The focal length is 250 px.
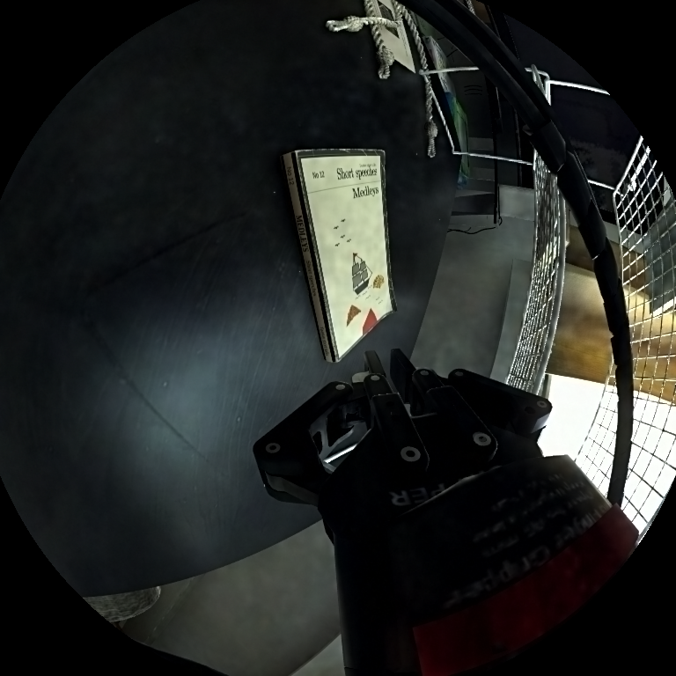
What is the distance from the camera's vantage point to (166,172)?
8.6 centimetres

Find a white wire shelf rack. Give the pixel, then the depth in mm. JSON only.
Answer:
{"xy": [538, 376], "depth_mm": 138}

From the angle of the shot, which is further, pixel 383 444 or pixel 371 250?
pixel 371 250

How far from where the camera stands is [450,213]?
0.476m

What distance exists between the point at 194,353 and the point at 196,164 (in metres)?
0.108

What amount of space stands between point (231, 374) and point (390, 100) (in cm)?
34.3

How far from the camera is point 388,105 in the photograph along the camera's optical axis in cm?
20.4

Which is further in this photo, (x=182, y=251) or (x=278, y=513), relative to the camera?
(x=278, y=513)

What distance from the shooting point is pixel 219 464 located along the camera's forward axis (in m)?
0.163

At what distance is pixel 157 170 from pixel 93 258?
5.2cm

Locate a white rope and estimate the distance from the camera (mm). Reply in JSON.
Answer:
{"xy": [382, 56], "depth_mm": 149}

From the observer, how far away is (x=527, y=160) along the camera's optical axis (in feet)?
1.792

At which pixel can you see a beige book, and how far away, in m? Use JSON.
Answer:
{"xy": [351, 268], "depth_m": 0.208}

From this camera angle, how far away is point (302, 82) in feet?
0.388

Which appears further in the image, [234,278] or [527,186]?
[527,186]

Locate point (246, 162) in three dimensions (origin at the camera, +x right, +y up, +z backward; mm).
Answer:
(-55, 106, -119)

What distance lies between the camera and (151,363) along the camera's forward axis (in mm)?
110

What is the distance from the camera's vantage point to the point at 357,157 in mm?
168

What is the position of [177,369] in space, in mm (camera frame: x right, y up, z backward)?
(-93, -18, -124)

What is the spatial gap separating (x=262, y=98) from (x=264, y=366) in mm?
192
